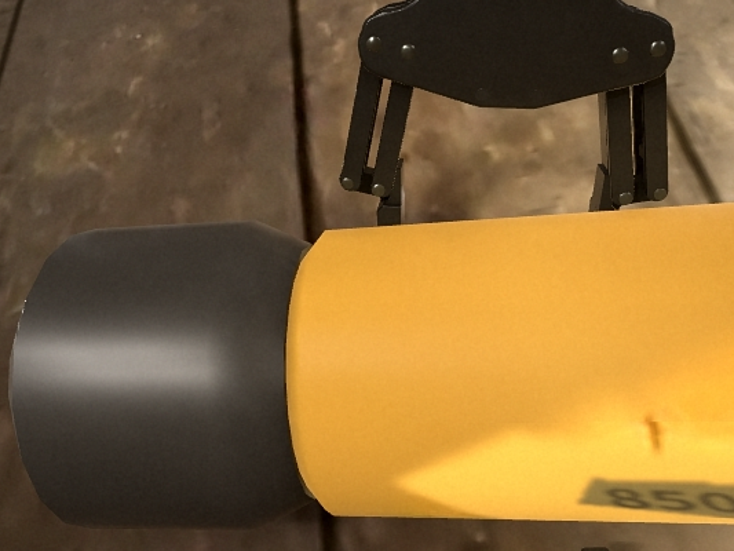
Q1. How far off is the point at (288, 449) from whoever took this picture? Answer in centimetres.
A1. 17.8 cm

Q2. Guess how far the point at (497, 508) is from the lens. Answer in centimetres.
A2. 17.7 cm

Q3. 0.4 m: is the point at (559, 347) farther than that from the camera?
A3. No

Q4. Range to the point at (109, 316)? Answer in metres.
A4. 0.178 m

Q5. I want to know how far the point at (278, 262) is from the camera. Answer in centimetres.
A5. 18.9 cm

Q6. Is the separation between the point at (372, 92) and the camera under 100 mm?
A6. No

